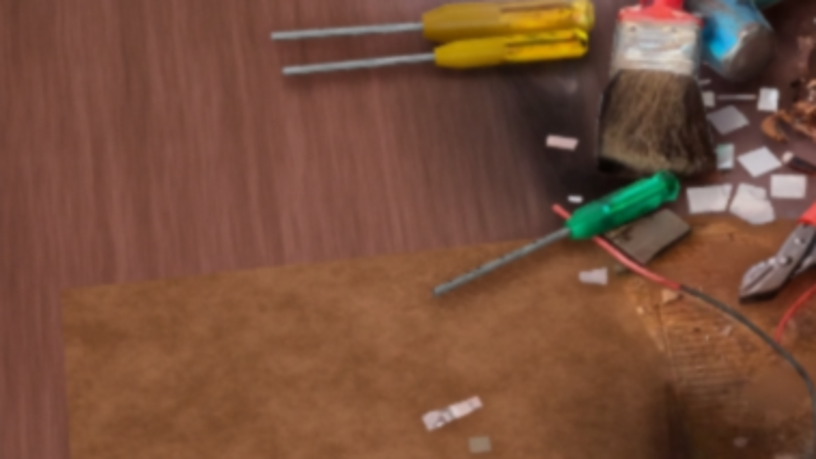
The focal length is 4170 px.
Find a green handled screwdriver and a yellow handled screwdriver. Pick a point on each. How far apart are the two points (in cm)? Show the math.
Green handled screwdriver: pixel (578, 229), depth ≈ 233.5 cm
Yellow handled screwdriver: pixel (554, 16), depth ≈ 246.2 cm
Offset across the image ≈ 12.9 cm
Depth offset = 246.2 − 233.5 = 12.7 cm
Total distance = √(offset across the image² + depth offset²) = √(12.9² + 12.7²) = 18.1 cm
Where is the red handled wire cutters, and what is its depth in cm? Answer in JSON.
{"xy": [769, 272], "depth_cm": 230.8}
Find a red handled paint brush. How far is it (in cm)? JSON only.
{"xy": [657, 91], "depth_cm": 238.7}
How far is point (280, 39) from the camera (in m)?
2.47
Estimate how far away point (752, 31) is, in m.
2.42
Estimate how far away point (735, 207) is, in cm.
235.8
